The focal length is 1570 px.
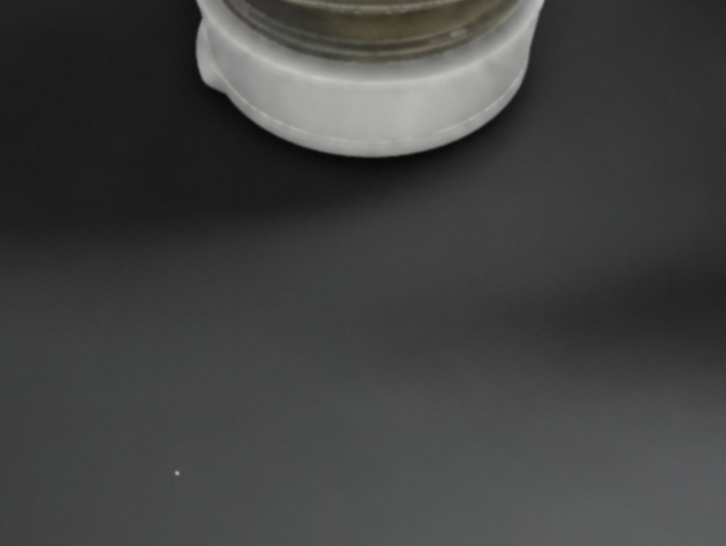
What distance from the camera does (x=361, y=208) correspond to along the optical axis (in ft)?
0.571

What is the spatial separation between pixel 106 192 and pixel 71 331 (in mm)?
20

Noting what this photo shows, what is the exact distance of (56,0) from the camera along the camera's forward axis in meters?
0.197

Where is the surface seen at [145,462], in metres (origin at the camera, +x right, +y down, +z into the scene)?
(-0.021, 0.018, 0.152)

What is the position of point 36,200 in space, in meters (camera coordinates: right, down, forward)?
(-0.036, -0.008, 0.175)

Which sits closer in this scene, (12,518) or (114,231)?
(12,518)

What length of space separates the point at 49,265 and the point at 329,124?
3.4 centimetres

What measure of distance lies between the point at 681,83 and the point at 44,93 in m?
0.076

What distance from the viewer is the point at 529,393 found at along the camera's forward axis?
15.7cm

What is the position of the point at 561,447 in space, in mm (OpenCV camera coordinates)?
(20, 17, 153)

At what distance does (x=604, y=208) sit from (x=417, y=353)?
29 millimetres

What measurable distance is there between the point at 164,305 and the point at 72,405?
15 mm

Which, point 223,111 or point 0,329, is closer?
point 0,329

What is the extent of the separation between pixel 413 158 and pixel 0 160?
0.046 metres

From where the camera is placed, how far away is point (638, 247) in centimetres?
17.0

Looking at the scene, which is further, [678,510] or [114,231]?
[114,231]

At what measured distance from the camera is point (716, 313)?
164mm

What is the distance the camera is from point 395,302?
16.5 cm

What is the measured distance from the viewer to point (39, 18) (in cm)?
19.5

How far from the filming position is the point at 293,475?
151 mm

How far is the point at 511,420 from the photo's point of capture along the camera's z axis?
6.12 inches
